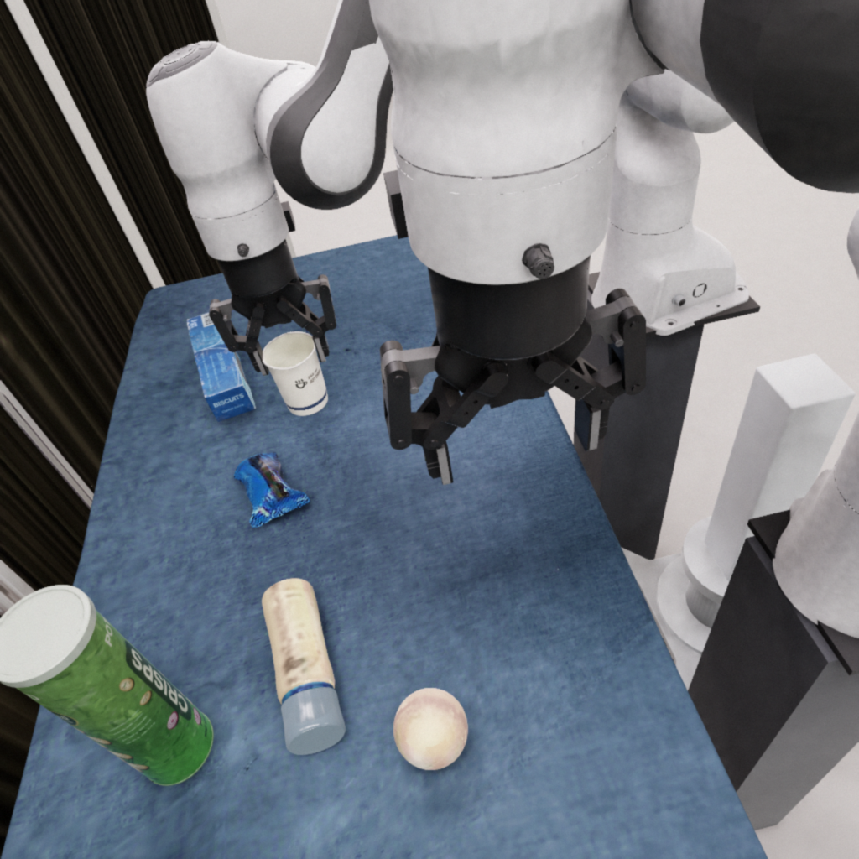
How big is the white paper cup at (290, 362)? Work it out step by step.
Real size ≈ 10.6 cm
Edges: (283, 333), (305, 415)
Apparent size = √((305 - 283)² + (415 - 333)²) = 85 px
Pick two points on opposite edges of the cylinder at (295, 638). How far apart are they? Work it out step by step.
Real size ≈ 5.0 cm
Edges: (270, 644), (322, 632)
Apparent size = √((322 - 270)² + (644 - 632)²) = 53 px
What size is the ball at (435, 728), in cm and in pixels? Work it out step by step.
Real size ≈ 6.3 cm
Edges: (393, 728), (467, 728)
Apparent size = 467 - 393 = 74 px
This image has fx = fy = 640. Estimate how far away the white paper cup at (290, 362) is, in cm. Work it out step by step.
Depth = focal length · real size / apparent size = 640 · 10.6 / 85 = 79.8 cm
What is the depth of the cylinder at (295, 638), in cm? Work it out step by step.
Depth = focal length · real size / apparent size = 640 · 5.0 / 53 = 60.4 cm
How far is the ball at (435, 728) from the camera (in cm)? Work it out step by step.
Depth = focal length · real size / apparent size = 640 · 6.3 / 74 = 54.5 cm
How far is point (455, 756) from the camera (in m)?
0.536
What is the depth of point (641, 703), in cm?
57.9
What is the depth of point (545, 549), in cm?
70.3
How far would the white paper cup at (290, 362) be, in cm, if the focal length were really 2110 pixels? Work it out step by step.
Depth = focal length · real size / apparent size = 2110 · 10.6 / 85 = 263.1 cm
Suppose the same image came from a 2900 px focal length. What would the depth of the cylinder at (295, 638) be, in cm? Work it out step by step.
Depth = focal length · real size / apparent size = 2900 · 5.0 / 53 = 273.6 cm
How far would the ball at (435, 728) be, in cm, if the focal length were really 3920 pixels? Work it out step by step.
Depth = focal length · real size / apparent size = 3920 · 6.3 / 74 = 333.7 cm
